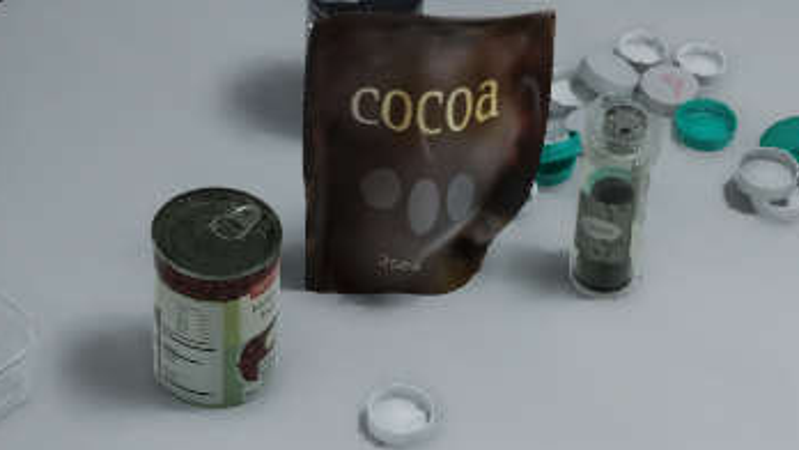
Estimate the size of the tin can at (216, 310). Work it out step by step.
True size ≈ 13.0 cm
Opposite edges: (216, 186), (216, 408)
Apparent size = 408 - 186 = 222 px
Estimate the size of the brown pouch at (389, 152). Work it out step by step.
True size ≈ 14.4 cm
Opposite edges: (303, 152), (541, 152)
Apparent size = 541 - 303 = 238 px
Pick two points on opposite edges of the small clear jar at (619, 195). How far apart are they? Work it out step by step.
True size ≈ 4.1 cm
Opposite edges: (579, 190), (647, 199)
Apparent size = √((647 - 579)² + (199 - 190)²) = 69 px
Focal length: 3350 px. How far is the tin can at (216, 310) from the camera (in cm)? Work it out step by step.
Distance = focal length × true size / apparent size = 3350 × 13.0 / 222 = 196.2 cm
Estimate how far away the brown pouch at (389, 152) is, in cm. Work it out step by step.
Distance = focal length × true size / apparent size = 3350 × 14.4 / 238 = 202.7 cm
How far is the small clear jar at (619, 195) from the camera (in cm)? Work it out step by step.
Distance = focal length × true size / apparent size = 3350 × 4.1 / 69 = 199.1 cm
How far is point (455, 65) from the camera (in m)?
1.966
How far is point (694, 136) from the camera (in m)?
2.159
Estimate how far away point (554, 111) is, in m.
2.176
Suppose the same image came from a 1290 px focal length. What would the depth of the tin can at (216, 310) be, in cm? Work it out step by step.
Distance = focal length × true size / apparent size = 1290 × 13.0 / 222 = 75.5 cm
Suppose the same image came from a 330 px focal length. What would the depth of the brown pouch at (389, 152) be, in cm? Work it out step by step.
Distance = focal length × true size / apparent size = 330 × 14.4 / 238 = 20.0 cm
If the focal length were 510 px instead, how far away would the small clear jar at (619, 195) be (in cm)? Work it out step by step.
Distance = focal length × true size / apparent size = 510 × 4.1 / 69 = 30.3 cm
